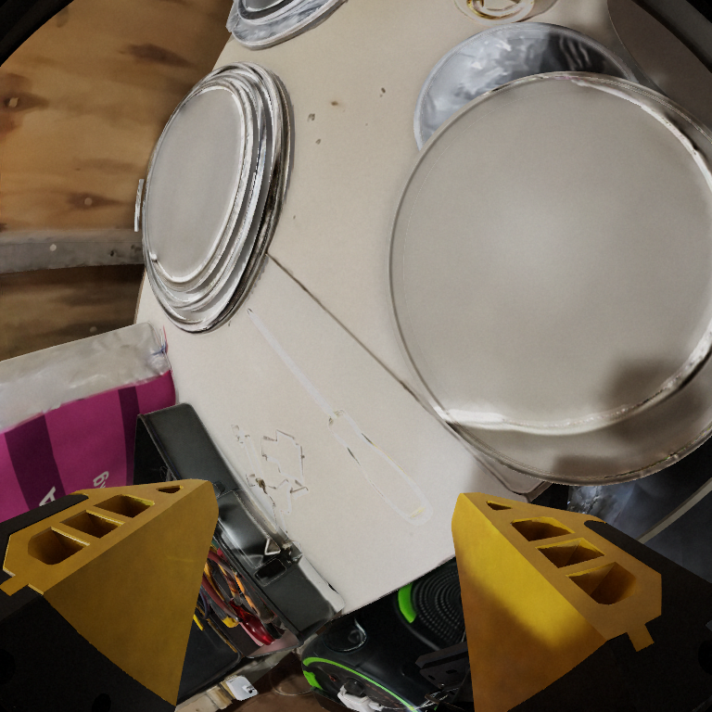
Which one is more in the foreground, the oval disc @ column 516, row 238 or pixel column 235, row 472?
The oval disc @ column 516, row 238.
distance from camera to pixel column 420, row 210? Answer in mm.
Roughly 215 mm.
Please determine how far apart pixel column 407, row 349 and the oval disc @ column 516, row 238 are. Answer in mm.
Roughly 103 mm.
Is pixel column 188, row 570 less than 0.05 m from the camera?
No.
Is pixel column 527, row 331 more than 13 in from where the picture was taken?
No.
